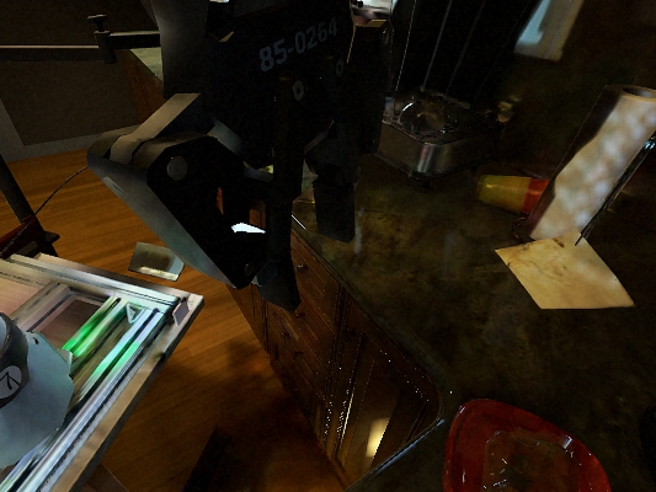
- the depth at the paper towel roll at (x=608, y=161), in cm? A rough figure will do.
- About 56 cm
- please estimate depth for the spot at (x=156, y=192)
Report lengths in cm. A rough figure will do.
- About 8 cm
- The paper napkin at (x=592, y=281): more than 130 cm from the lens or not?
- No
